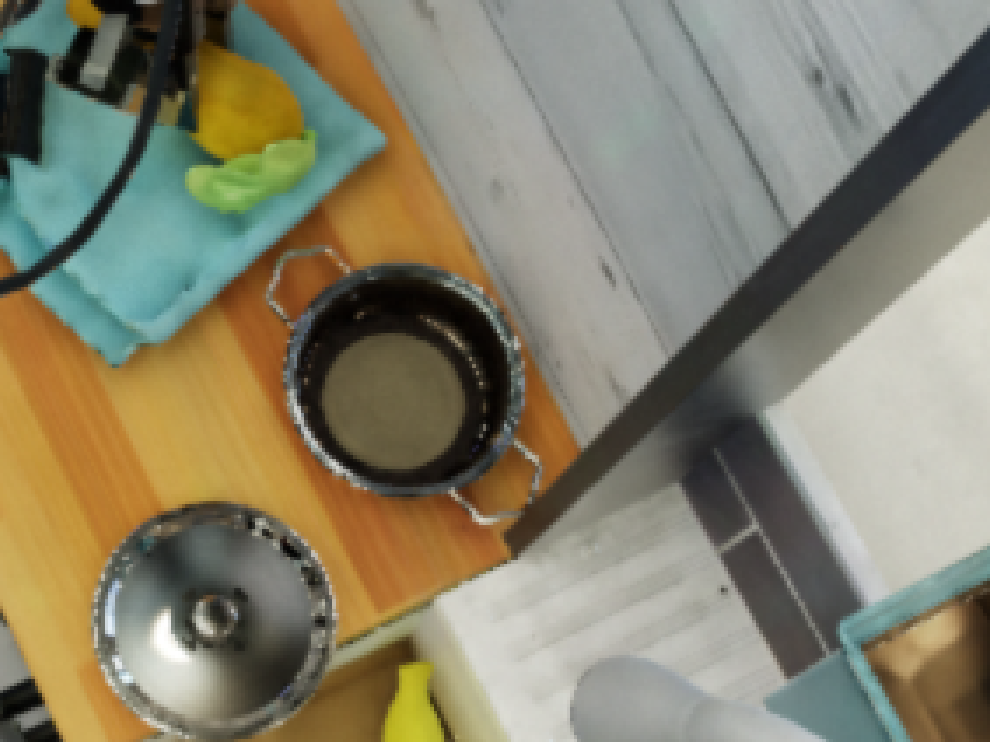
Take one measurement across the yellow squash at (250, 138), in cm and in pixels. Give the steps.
Physical size ≈ 6.0 cm
Edges: (241, 213), (260, 63)
Apparent size = sqrt((260 - 241)^2 + (213 - 63)^2) = 151 px
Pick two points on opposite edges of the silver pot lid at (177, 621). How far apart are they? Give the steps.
Physical size ≈ 9.8 cm
Edges: (90, 621), (334, 621)
Apparent size = 334 - 90 = 244 px
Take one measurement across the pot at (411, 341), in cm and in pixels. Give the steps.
Physical size ≈ 9.9 cm
Edges: (286, 404), (523, 363)
Apparent size = sqrt((523 - 286)^2 + (404 - 363)^2) = 241 px
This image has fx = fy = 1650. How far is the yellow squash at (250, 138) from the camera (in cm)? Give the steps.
Depth = focal length * physical size / apparent size = 1650 * 6.0 / 151 = 65.6 cm
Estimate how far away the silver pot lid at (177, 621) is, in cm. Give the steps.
Depth = focal length * physical size / apparent size = 1650 * 9.8 / 244 = 66.3 cm
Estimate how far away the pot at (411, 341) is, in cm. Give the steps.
Depth = focal length * physical size / apparent size = 1650 * 9.9 / 241 = 67.8 cm
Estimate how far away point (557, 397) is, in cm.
70.0
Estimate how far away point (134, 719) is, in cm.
65.9
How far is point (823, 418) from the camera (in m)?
1.333
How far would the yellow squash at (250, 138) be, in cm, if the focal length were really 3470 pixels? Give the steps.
Depth = focal length * physical size / apparent size = 3470 * 6.0 / 151 = 137.9 cm
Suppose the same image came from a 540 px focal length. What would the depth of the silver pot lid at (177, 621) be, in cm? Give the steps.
Depth = focal length * physical size / apparent size = 540 * 9.8 / 244 = 21.7 cm
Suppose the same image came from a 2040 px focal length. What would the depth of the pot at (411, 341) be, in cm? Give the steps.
Depth = focal length * physical size / apparent size = 2040 * 9.9 / 241 = 83.8 cm
